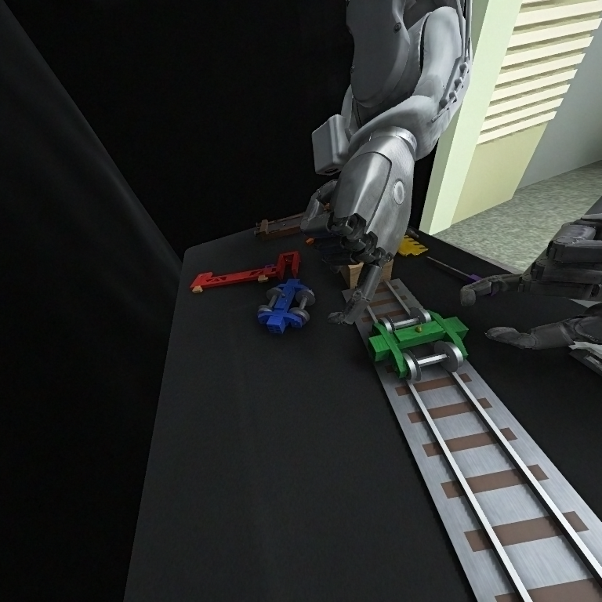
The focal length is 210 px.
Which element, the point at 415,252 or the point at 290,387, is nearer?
the point at 290,387

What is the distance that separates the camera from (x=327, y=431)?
0.232 m

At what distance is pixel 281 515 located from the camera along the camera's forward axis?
189 millimetres

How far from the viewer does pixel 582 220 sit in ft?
0.643

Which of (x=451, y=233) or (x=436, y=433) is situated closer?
(x=436, y=433)

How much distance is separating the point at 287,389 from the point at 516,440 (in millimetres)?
234

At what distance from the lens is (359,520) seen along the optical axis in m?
0.179

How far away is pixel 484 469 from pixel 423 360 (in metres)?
0.101

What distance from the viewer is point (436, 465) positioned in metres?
0.192

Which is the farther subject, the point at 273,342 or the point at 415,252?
the point at 415,252

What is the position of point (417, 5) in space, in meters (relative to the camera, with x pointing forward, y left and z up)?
(0.197, -0.110, 0.280)

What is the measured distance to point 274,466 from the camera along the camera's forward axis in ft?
0.710

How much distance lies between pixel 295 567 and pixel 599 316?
0.335 m

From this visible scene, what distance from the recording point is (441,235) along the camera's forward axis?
169.9 cm

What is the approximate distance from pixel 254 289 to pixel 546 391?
17.57 inches

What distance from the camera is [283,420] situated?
0.247m

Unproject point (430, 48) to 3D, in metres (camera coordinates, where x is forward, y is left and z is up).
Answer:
(0.164, -0.103, 0.199)
